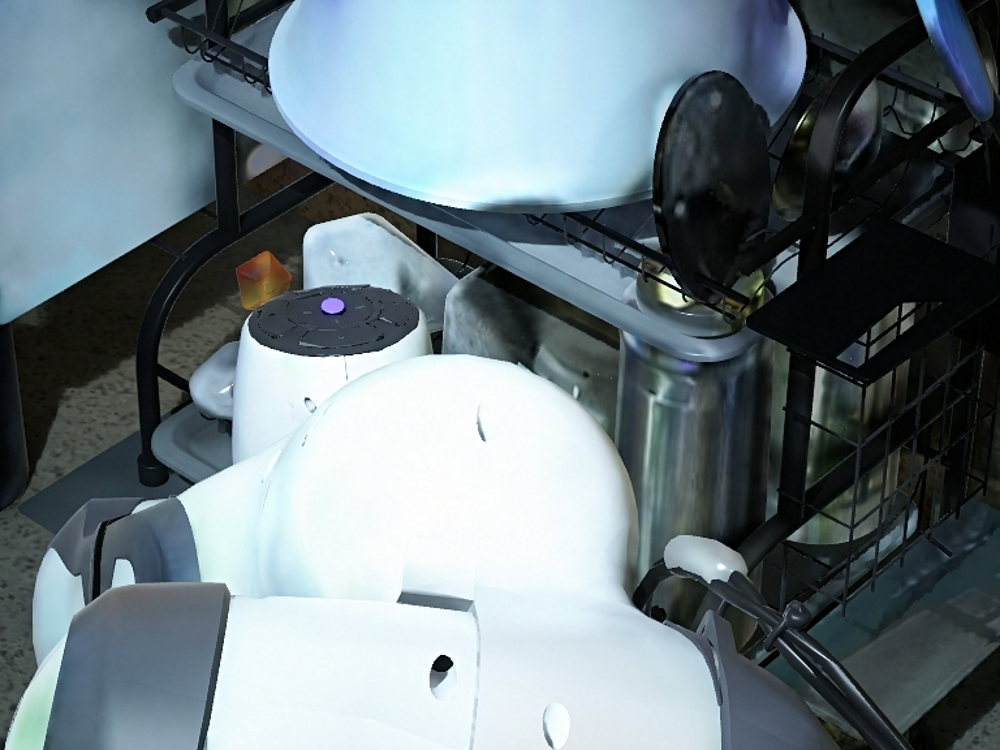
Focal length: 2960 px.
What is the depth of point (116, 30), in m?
1.588
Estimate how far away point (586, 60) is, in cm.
139.7
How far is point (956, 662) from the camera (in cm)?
153.2
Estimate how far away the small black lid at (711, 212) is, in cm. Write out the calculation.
Actual span ≈ 10.9 cm
Endpoints: (711, 70), (711, 303)
Span in pixels = 303 - 70 = 233 px
Distance = focal length · actual span / span in pixels = 2960 · 10.9 / 233 = 138.5 cm
